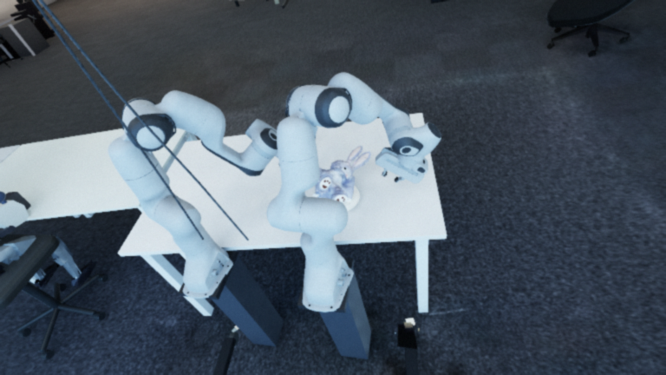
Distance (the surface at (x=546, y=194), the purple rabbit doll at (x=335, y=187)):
161 centimeters
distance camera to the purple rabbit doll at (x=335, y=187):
133 centimeters
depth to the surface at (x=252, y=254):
230 centimeters
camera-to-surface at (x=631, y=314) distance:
160 centimeters
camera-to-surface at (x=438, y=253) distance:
203 centimeters
